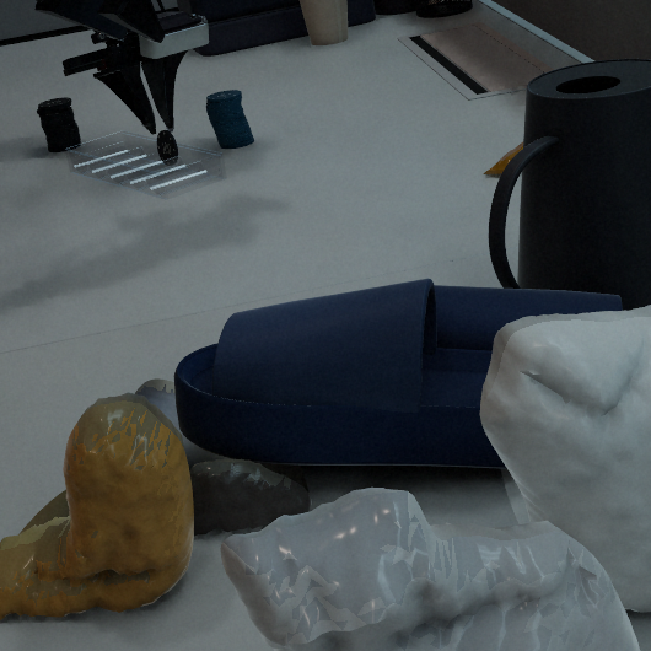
Query: Give the depth of the clear chip box at pixel <114, 150> relative to the camera. I need it in millimeters. Number only.
Result: 1778
Query: Give the depth of the flat rectangular panel at pixel <475, 48> relative to the camera. I need it in millimeters. Number only.
Result: 2018
Query: Give the depth of pixel <118, 324> relative to the camera. I need it in millimeters. Number only.
Result: 1287
Query: Give the depth of pixel <77, 473> relative to the camera. I need it in millimeters. Number only.
Result: 837
Query: Give the depth of pixel <383, 565> relative to the camera. I need it in millimeters. Number only.
Result: 566
